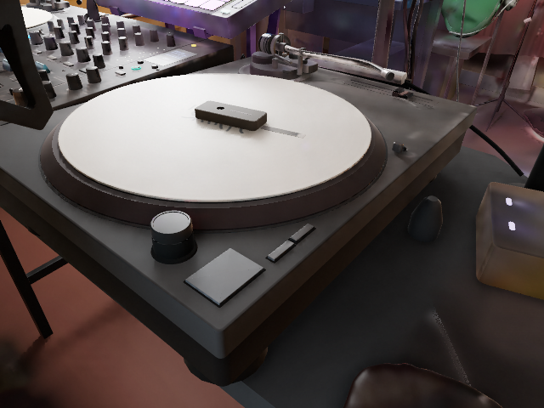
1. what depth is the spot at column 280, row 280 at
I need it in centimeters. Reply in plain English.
24.7 cm, roughly.
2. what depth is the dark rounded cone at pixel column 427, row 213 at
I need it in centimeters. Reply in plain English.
41.8 cm, roughly.
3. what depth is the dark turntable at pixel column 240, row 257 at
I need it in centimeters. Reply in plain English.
25.9 cm, roughly.
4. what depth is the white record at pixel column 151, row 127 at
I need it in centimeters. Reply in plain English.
38.8 cm, roughly.
